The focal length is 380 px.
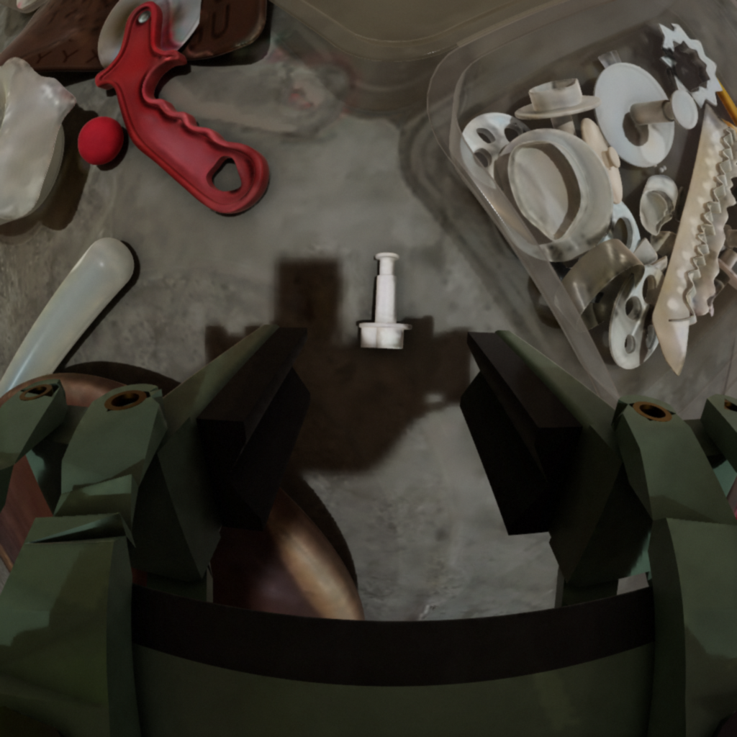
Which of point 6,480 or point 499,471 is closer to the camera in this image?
point 6,480

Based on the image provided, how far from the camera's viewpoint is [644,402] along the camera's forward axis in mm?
43

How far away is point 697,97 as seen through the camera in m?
0.12

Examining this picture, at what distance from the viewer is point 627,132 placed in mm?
127

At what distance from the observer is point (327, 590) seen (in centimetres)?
14.9

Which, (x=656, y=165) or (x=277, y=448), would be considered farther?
(x=656, y=165)

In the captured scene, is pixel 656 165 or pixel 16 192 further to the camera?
pixel 656 165

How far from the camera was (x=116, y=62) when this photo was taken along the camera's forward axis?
0.398 feet

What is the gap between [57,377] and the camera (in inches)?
5.32

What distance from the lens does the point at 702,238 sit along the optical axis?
12.8 cm

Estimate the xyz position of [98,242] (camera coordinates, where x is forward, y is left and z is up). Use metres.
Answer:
(0.140, 0.124, 0.058)

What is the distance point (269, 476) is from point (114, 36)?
0.779 ft

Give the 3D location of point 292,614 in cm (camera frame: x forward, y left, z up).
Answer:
(15.5, 3.6, -11.8)

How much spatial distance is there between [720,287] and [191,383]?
0.751ft

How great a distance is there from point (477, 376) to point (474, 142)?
0.344ft

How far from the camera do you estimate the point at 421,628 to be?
22 mm

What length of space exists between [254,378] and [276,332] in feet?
0.10
